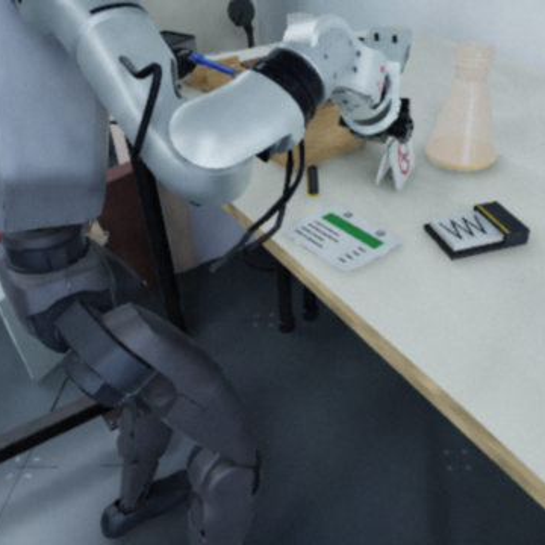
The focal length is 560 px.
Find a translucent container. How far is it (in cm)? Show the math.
Position in the image: (460, 108)
Edges: (460, 41), (460, 171)
Apparent size = 171 - 41 = 130 px
Actual size ≈ 17.2 cm
Distance from the camera = focal length × actual size / apparent size = 560 × 17.2 / 130 = 74.1 cm
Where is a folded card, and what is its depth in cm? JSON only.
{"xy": [401, 158], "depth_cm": 75.8}
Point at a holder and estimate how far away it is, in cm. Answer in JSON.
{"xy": [494, 215], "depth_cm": 66.4}
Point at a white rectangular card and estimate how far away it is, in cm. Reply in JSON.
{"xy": [338, 242], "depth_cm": 64.2}
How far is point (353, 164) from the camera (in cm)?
81.3
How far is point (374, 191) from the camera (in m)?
0.749
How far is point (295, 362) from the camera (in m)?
1.569
